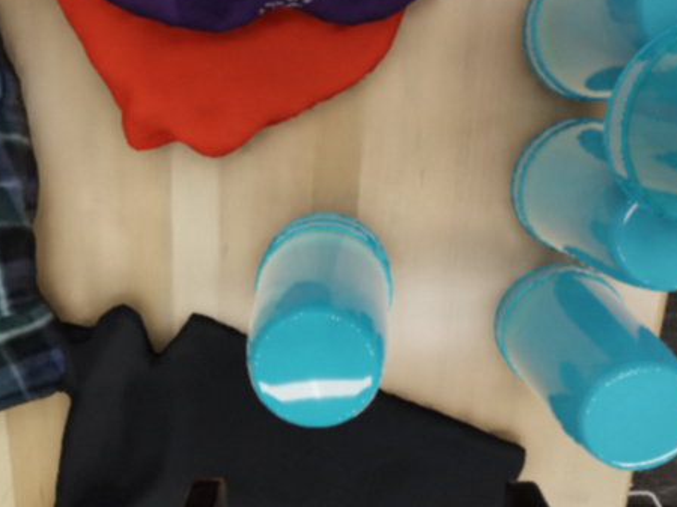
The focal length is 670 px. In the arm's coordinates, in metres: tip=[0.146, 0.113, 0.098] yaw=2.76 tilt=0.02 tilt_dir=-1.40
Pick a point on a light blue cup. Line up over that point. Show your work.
Light blue cup: at (315, 304)
Going straight down, the gripper lands at: (356, 345)
Offset right in the image ≈ -0.016 m
Offset up in the image ≈ 0.015 m
Image right, in the arm's axes = (cos(yaw), sin(yaw)) = (cos(2.76), sin(2.76)) = (-0.928, 0.372)
Image up, in the arm's axes = (-sin(yaw), cos(yaw)) = (-0.372, -0.928)
Move = offset right × image right + offset up × image up = -0.016 × (-0.928, 0.372) + 0.015 × (-0.372, -0.928) = (0.009, -0.020) m
Target = tip + move = (0.146, 0.113) + (0.009, -0.020) = (0.155, 0.093) m
Distance to move = √(0.009² + (-0.020)²) = 0.022 m
Already lined up (within 0.02 m)? 0.022 ≥ 0.02, so no
